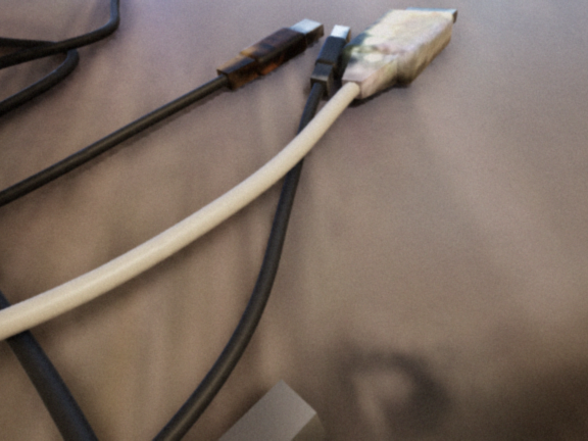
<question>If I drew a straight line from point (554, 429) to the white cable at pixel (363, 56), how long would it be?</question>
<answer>4.3 inches</answer>
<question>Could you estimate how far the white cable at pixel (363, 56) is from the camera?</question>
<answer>5.4 inches</answer>
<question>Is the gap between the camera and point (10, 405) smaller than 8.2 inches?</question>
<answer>Yes</answer>
